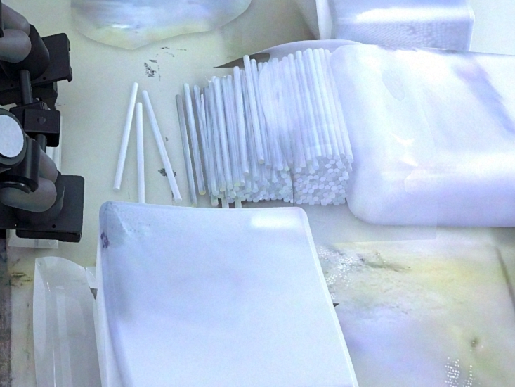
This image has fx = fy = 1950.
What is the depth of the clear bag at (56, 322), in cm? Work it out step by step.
Physical size ≈ 6.8 cm
Edges: (33, 324), (97, 320)
Size in pixels = √((97 - 33)² + (324 - 320)²) = 64 px
Depth = focal length × physical size / size in pixels = 1950 × 6.8 / 64 = 207.2 cm
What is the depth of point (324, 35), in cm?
256.1
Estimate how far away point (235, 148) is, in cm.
235.4
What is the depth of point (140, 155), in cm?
235.9
